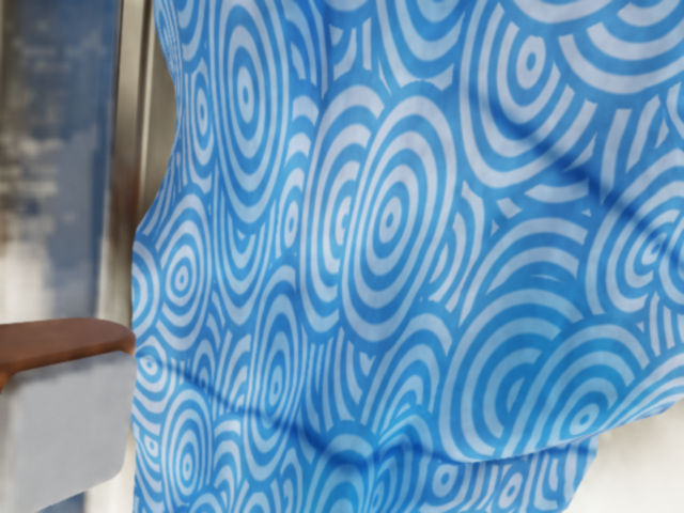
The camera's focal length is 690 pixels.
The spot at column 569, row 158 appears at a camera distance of 12 cm.
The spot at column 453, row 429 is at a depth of 13 cm.
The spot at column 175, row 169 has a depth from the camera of 13 cm.
